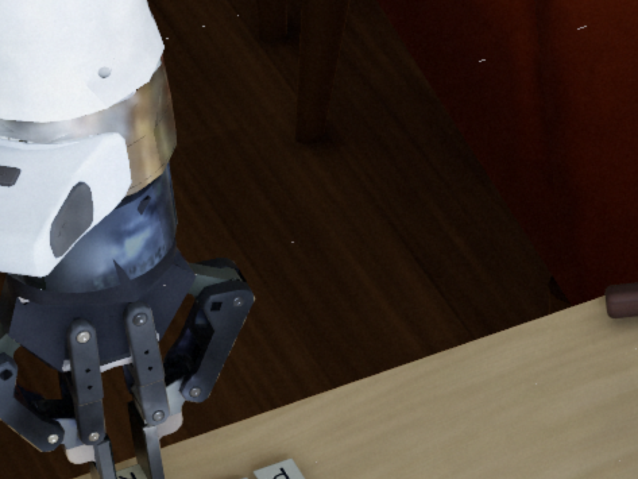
Please determine whether the spot at (433, 60) is closer to the camera than the letter tile near (285, 478).
=> nope
What distance separates the spot at (74, 100) from the letter tile near (285, 478)?
=> 0.26 metres
Could you figure out which of the spot at (522, 343) and the spot at (74, 100) is farther away?
=> the spot at (522, 343)
How far away from the viewer does the spot at (553, 396) sit?
=> 1.90 metres
Estimate the camera's range to the spot at (173, 51).
=> 3.51 metres
What's the depth of the spot at (403, 443) in this frame?
=> 1.89 metres
Check whether the distance from the camera to the spot at (551, 394) exceeds 1.5 metres.
=> yep
The spot at (522, 343) is how far from the spot at (173, 51)?
=> 1.60 metres
